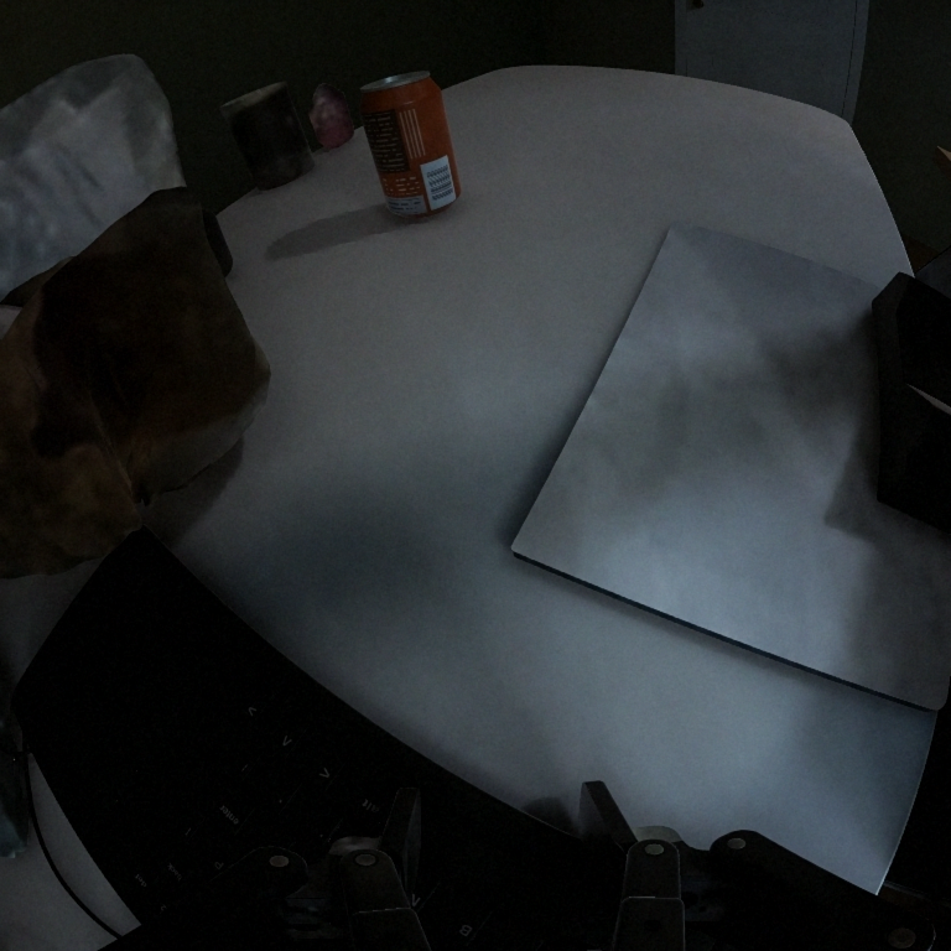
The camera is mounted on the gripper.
lateral delta fingertips to the drink can near x=401, y=167
Round it.
Answer: 6 centimeters left.
is it lined up with the spot at pixel x=552, y=789 within 0.7 centimeters or not
Yes or no?
Answer: No.
Across and up/down, how far is the brown hollow container near x=97, y=379 from where the TCP is pointing? Round it.
Answer: 22 centimeters left, 16 centimeters up.
Are the gripper fingertips closer than 10 centimeters to the spot at pixel x=86, y=596? Yes or no?
Answer: No.
